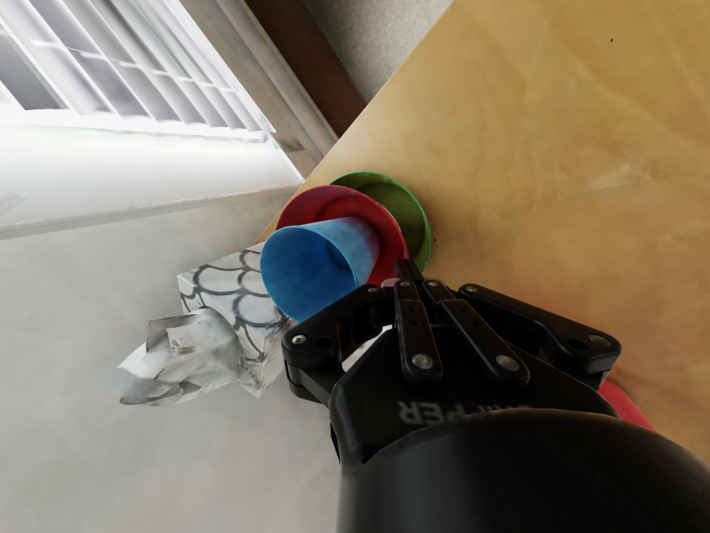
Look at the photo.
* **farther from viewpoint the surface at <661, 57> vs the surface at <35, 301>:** surface at <35, 301>
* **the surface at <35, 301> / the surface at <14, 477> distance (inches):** 6.2
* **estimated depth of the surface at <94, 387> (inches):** 9.5
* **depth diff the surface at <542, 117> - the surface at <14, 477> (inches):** -1.3
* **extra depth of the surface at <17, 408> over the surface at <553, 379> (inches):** 5.3
